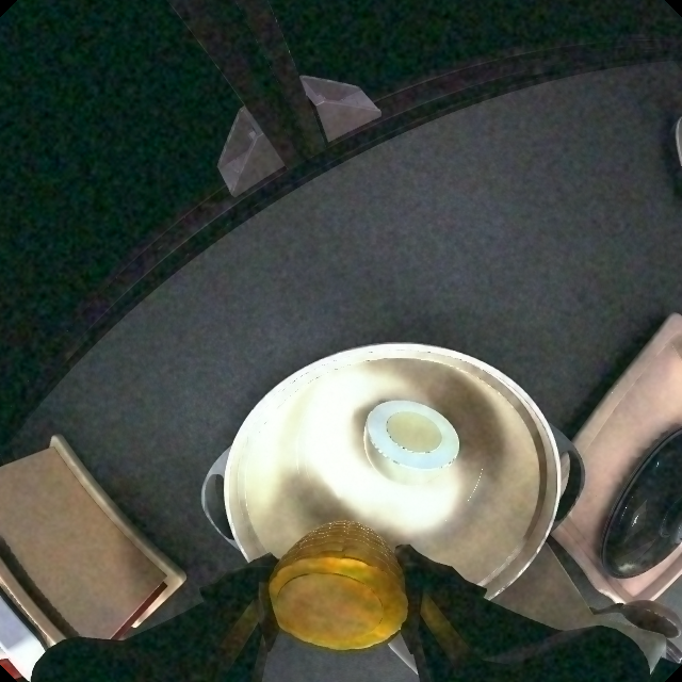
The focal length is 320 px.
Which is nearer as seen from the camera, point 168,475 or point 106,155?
point 106,155

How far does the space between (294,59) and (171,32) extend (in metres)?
0.05

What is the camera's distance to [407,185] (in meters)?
0.14

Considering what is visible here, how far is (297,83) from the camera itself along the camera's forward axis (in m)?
0.08

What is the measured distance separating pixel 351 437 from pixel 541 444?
8.5cm

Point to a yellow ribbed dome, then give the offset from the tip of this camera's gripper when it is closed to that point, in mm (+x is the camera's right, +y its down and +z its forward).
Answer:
(346, 568), offset (2, -18, -22)

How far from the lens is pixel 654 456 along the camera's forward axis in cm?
11.5

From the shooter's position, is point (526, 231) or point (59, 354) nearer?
point (526, 231)

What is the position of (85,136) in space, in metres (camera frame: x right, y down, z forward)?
(-0.089, -0.071, 0.072)

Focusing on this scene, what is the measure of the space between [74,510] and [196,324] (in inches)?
6.49

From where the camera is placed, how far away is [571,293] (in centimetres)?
13.2

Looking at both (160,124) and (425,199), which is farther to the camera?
(425,199)

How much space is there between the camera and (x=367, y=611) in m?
0.06

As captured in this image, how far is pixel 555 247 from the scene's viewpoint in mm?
132

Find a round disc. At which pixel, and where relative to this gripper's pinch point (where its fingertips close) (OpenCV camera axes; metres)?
[392, 426], offset (0.020, -0.038, 0.036)

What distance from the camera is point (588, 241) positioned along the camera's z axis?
129 mm

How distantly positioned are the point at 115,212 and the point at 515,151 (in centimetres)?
20.1

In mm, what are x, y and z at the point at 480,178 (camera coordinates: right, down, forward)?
(69, -80, 136)

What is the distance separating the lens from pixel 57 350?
16.2 cm
